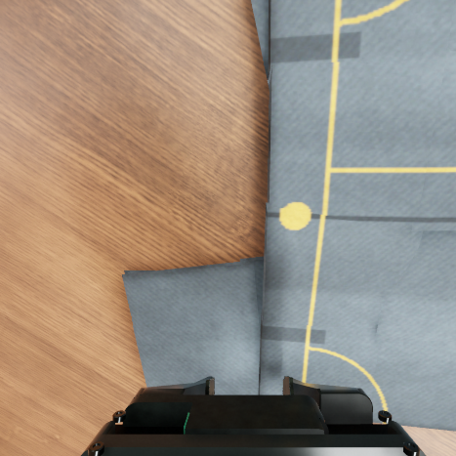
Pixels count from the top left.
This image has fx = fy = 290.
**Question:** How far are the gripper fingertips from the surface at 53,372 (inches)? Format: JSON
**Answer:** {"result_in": 6.6}

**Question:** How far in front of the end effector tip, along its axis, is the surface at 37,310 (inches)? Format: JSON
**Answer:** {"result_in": 1.5}

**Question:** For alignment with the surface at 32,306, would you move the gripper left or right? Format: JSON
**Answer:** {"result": "left"}

